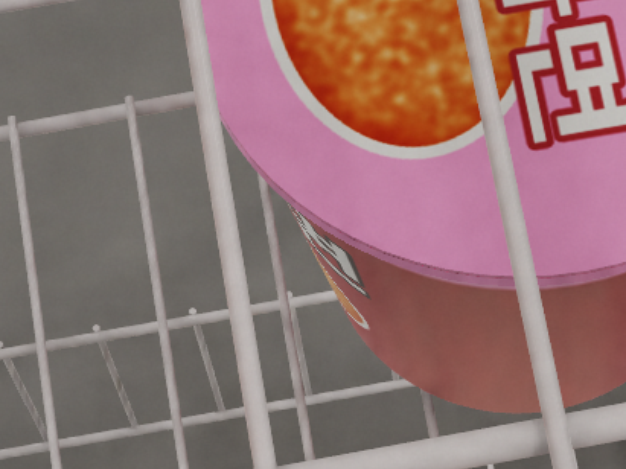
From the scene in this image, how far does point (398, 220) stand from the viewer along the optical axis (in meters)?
0.39

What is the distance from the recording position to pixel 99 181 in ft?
2.86

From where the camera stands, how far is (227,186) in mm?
220

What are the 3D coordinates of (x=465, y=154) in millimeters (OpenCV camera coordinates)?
(23, -12, 392)

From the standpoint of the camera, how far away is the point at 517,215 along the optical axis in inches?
8.55

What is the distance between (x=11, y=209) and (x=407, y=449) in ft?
2.19

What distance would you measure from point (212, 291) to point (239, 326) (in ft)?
2.10

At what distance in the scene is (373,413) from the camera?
83.3 centimetres

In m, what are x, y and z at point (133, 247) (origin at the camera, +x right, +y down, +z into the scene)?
(-0.059, 0.004, 0.862)

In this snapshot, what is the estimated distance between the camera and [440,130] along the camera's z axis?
1.292 feet

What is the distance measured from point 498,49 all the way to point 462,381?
91 mm

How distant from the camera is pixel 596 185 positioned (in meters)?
0.39

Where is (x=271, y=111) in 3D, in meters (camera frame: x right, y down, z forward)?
(-0.006, -0.019, 0.398)

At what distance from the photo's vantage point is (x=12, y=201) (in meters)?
0.87

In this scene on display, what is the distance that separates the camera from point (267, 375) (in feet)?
2.76
